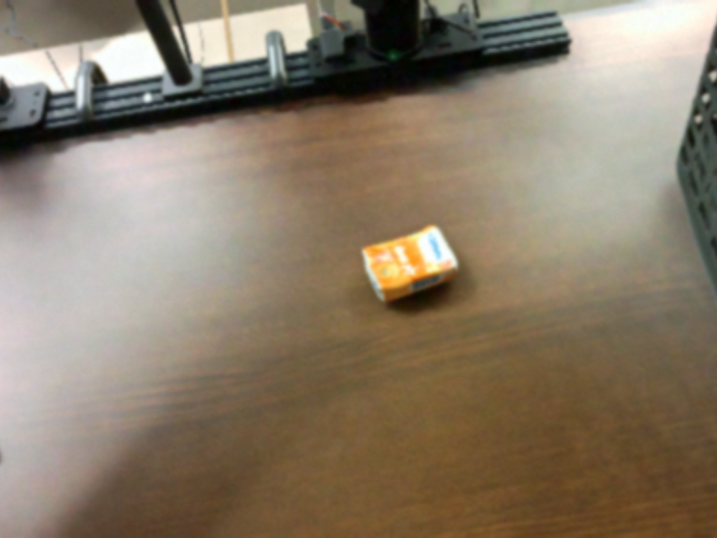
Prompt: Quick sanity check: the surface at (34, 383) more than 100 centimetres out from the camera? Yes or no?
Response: no

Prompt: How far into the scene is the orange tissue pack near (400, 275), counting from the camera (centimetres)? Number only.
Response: 53

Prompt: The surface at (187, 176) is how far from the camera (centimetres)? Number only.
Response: 66

